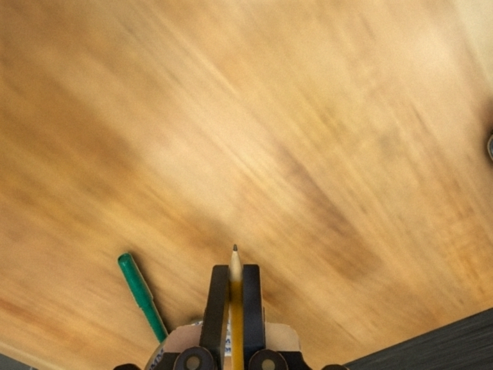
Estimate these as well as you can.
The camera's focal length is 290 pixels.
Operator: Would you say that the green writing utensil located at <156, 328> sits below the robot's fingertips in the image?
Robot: yes
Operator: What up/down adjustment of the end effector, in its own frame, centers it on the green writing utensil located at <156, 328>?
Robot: down by 0.079 m
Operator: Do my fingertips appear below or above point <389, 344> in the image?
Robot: above
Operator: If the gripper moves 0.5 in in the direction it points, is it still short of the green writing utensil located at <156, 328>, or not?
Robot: yes
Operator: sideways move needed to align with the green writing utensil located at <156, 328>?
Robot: left by 0.056 m
